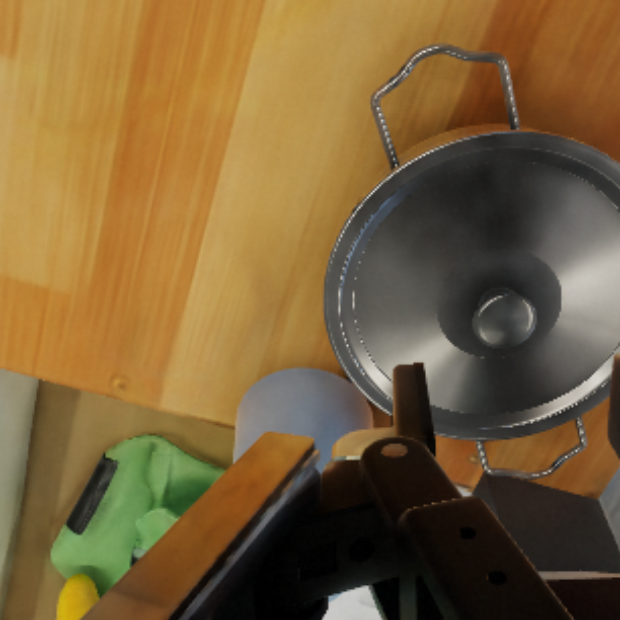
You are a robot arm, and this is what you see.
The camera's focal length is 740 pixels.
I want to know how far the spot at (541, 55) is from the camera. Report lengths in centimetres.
Approximately 20.0 cm.
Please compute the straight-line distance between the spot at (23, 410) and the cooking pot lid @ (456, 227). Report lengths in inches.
roughly 9.5 in
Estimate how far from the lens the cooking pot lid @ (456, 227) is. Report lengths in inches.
7.6 in from the camera.
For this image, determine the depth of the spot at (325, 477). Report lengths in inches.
The spot at (325, 477) sits about 5.0 in away.
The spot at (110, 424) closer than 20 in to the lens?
Yes.
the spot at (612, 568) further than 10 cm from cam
Yes.
